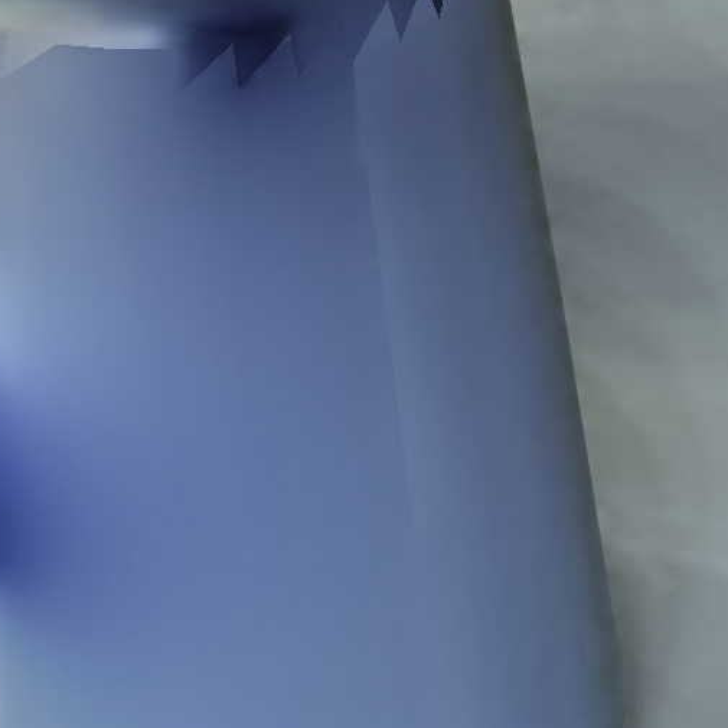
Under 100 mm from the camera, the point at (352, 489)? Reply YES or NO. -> NO
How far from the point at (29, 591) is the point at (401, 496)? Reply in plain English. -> About 32 mm apart.
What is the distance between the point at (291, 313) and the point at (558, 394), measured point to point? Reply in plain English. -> roughly 38 mm
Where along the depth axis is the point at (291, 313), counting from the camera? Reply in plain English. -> The depth is 177 mm.
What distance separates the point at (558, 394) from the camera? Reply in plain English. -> It's 206 mm away.
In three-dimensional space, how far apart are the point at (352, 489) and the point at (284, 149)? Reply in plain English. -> It comes to 31 mm.
